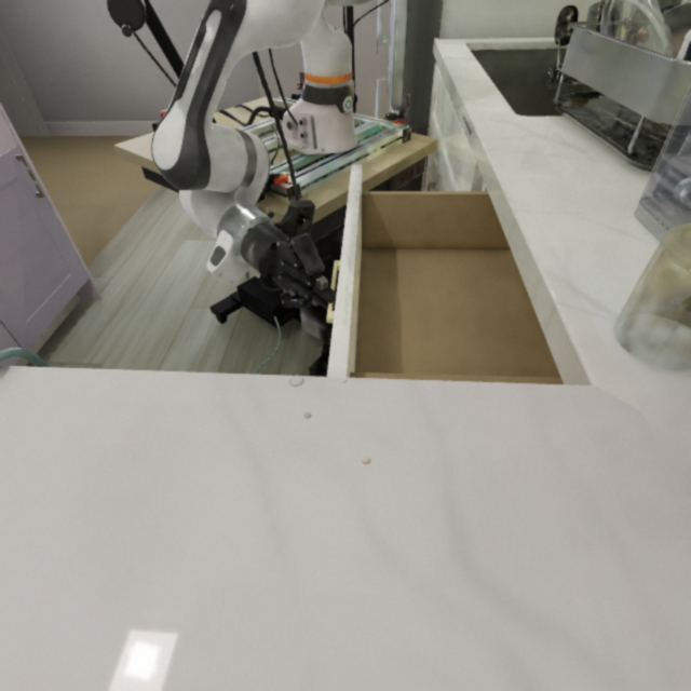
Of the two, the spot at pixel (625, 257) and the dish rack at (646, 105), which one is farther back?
dish rack at (646, 105)
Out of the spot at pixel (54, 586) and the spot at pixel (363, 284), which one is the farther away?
spot at pixel (363, 284)
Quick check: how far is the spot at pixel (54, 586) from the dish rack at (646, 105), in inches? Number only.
29.8
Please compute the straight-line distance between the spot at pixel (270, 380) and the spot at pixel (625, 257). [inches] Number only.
14.9
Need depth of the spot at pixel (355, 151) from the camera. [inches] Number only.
42.4
